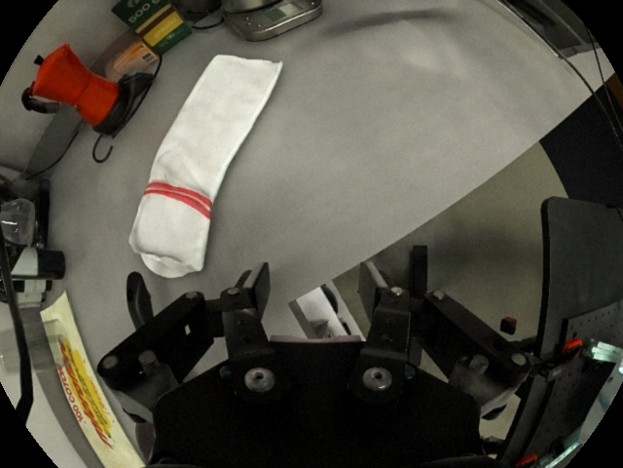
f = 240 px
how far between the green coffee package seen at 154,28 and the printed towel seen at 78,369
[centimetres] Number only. 80.0
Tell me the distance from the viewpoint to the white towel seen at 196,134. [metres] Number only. 0.293
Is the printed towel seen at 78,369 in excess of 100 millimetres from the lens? Yep
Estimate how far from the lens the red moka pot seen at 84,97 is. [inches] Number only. 9.4
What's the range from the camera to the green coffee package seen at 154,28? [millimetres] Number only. 285
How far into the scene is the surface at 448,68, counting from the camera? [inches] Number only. 10.3
